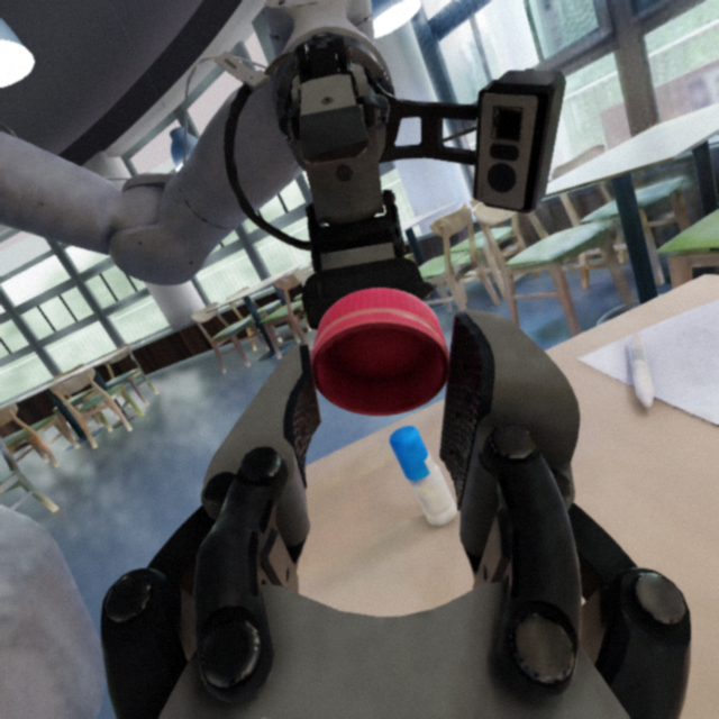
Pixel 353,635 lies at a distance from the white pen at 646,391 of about 386 mm.
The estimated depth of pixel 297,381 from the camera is 113 mm.
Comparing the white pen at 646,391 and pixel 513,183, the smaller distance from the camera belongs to pixel 513,183.
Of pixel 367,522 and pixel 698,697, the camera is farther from pixel 367,522.
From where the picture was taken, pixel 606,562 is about 82 mm away.
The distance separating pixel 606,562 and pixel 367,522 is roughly 323 mm.
